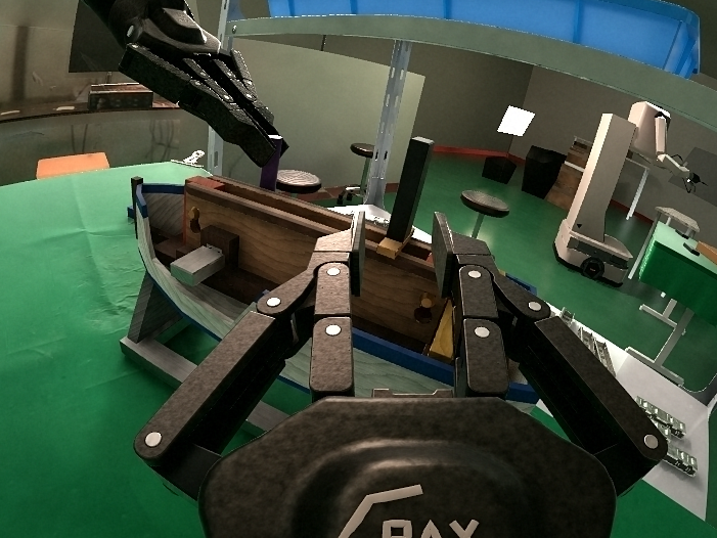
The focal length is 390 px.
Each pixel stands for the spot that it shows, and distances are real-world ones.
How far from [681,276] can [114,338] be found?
1948 mm

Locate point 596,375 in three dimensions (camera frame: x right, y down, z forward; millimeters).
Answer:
(60, 26, 82)

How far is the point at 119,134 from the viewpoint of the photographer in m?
1.61

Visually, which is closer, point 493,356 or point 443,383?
point 493,356

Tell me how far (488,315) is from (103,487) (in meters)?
0.22

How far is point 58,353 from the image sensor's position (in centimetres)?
23.7

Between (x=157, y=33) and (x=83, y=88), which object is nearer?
(x=157, y=33)

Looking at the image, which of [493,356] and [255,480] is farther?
[493,356]

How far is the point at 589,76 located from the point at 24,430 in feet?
1.50

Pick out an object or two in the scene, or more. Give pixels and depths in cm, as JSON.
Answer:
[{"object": "black handle", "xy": [406, 192], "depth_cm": 18.6}, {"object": "pale grey block", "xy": [188, 267], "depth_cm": 20.4}]

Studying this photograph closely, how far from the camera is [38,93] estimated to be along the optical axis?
47.66 inches

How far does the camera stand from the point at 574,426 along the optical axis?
0.286 feet

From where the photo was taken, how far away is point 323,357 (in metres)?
0.09

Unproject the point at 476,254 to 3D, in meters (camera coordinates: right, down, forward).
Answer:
(0.041, -0.005, 0.130)

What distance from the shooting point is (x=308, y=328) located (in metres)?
0.12

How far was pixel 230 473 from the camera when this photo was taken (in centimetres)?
6.2

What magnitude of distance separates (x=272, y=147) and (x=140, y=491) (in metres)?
0.23

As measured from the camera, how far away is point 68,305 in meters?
0.29
